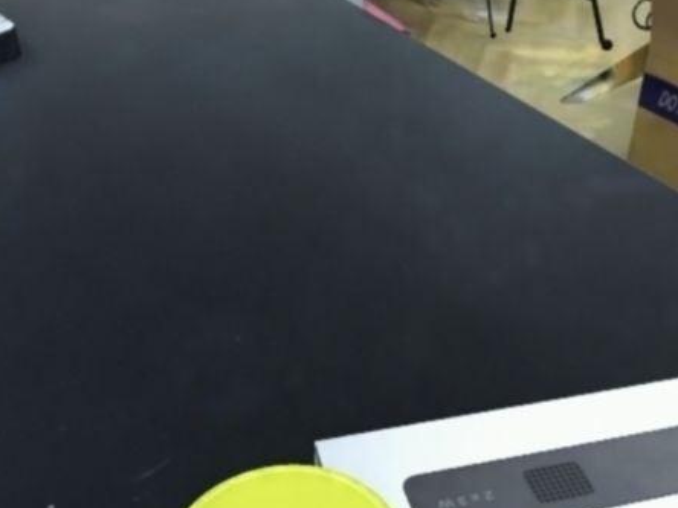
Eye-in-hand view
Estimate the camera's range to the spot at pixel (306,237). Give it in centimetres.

I'd estimate 43.6 centimetres.

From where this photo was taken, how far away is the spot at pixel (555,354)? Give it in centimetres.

35.7 centimetres.

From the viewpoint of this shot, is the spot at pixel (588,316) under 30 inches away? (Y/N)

Y

